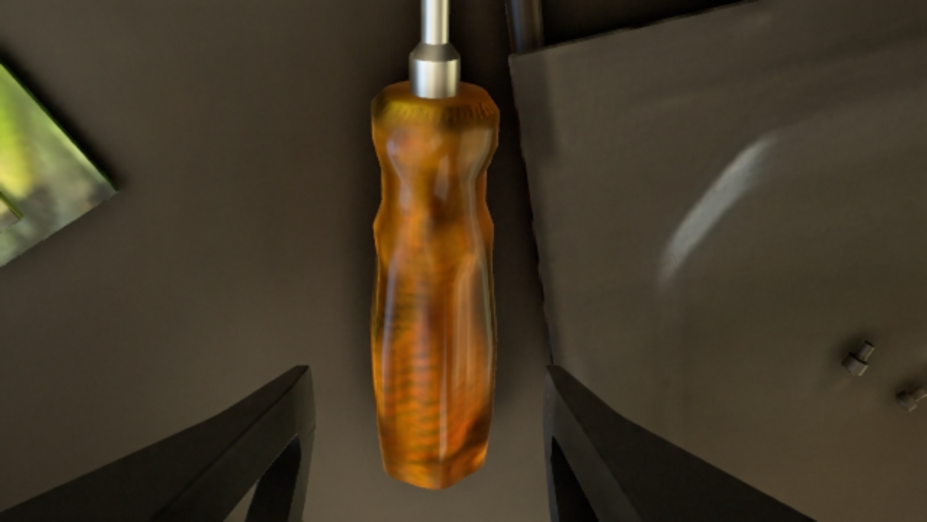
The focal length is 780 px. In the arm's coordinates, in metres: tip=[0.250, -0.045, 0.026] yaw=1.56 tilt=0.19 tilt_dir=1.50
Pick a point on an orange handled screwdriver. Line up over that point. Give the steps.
Orange handled screwdriver: pixel (458, 135)
Spot straight below the gripper: (409, 316)
Offset right in the picture ≈ 0.011 m
Offset up in the picture ≈ 0.043 m
Picture right, in the arm's axes = (cos(yaw), sin(yaw)) = (cos(1.56), sin(1.56)) = (0.011, 1.000)
Picture up, in the arm's axes = (-sin(yaw), cos(yaw)) = (-1.000, 0.011)
Move = offset right × picture right + offset up × picture up = 0.011 × (0.011, 1.000) + 0.043 × (-1.000, 0.011) = (-0.043, 0.011) m
Goal = tip + move = (0.250, -0.045) + (-0.043, 0.011) = (0.207, -0.034) m
Distance to move = √((-0.043)² + 0.011²) = 0.044 m
Already lined up (within 0.02 m)? 0.044 ≥ 0.02, so no
